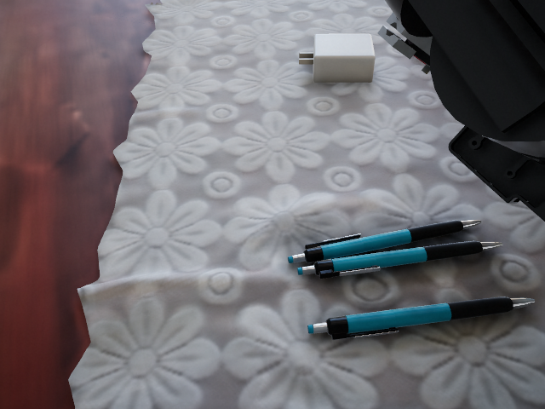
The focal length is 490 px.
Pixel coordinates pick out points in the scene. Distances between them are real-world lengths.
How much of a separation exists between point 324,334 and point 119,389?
122 millimetres

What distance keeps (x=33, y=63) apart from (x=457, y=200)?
468mm

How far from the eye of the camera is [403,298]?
0.315 metres

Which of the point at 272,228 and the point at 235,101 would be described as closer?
the point at 272,228

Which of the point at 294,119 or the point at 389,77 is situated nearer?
the point at 294,119

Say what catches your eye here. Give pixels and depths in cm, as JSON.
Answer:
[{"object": "white wall charger", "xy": [329, 54], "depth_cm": 48.1}]

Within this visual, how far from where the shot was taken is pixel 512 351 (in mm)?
286

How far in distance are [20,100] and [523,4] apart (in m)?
0.498

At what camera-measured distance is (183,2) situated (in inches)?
25.36

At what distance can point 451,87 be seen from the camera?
0.492 ft

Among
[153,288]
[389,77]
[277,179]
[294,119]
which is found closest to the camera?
[153,288]

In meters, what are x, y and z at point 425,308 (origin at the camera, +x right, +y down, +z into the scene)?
(0.093, 0.063, 0.298)

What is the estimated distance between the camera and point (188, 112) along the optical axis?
0.466 meters

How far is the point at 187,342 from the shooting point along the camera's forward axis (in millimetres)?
297

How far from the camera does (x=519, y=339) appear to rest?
29.1cm

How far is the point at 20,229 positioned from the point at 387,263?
27.0cm

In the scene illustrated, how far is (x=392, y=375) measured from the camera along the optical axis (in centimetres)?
27.9

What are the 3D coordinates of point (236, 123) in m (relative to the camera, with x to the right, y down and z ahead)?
(-0.033, -0.075, 0.454)
